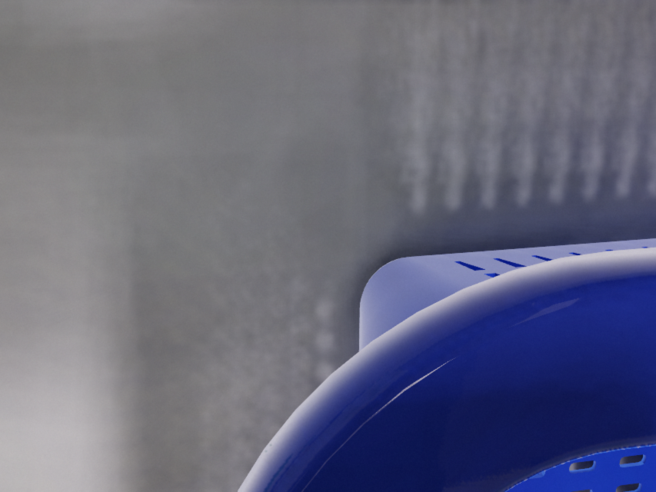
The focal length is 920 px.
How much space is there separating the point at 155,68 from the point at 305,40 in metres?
0.028

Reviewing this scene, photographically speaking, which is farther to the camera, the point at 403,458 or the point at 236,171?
the point at 236,171

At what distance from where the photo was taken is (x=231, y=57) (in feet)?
0.564

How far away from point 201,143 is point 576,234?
3.30 inches

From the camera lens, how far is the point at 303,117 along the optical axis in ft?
0.587

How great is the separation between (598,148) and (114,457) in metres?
0.121

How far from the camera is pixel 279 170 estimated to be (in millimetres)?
181

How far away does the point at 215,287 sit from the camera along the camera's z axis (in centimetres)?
18.7

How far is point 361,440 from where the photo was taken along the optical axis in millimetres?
74

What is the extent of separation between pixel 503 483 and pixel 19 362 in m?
0.129

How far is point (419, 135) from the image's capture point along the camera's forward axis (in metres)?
0.186

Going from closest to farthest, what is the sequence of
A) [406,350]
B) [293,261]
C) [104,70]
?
[406,350] → [104,70] → [293,261]

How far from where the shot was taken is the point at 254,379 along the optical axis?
196mm

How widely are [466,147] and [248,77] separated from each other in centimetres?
4.7

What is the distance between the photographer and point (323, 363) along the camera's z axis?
0.198 meters

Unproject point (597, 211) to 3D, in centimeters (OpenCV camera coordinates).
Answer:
(5.8, -0.8, 20.1)

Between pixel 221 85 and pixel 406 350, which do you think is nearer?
pixel 406 350

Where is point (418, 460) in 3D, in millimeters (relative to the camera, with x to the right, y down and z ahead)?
(7, 17, 75)

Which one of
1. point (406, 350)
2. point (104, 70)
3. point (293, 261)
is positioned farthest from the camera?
point (293, 261)

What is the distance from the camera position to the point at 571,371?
76mm

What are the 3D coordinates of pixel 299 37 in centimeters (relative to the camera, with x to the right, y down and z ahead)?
(-0.5, -3.9, 17.3)

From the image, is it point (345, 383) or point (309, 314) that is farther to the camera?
point (309, 314)

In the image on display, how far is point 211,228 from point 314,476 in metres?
0.112
